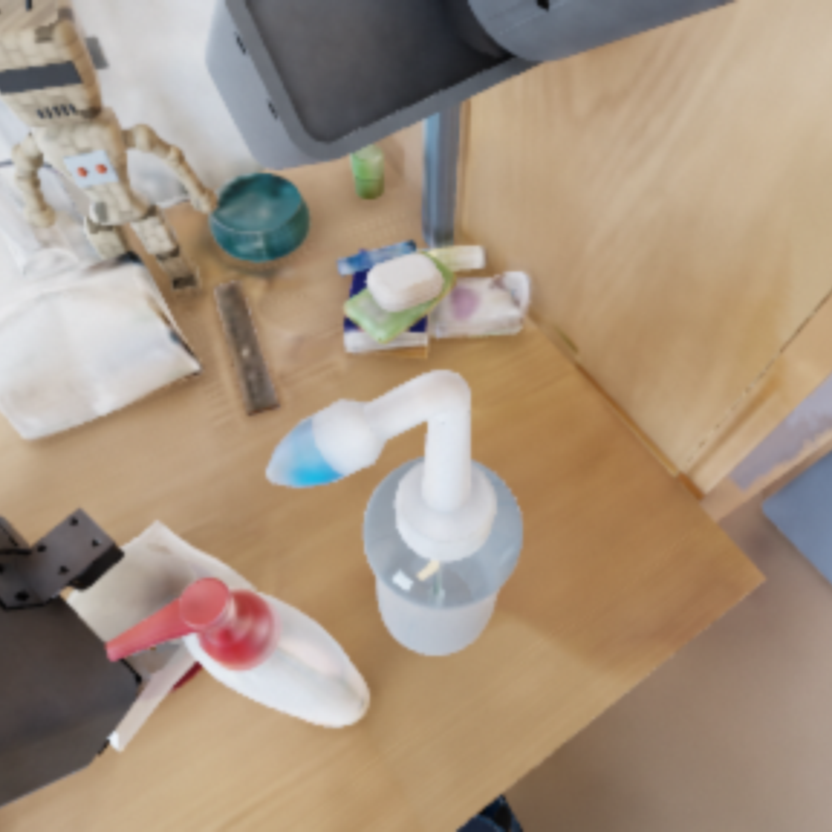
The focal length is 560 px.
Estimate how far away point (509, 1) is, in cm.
11.6
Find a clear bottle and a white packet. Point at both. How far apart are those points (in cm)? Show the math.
Clear bottle: pixel (472, 585), depth ≈ 22.1 cm
White packet: pixel (41, 379), depth ≈ 38.3 cm
Offset across the image ≈ 29.9 cm
Depth offset = 38.3 - 22.1 = 16.2 cm
Straight-line distance = sqrt(offset across the image^2 + depth offset^2) = sqrt(29.9^2 + 16.2^2) = 34.0 cm
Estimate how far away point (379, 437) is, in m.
0.151
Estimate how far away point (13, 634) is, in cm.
21.7
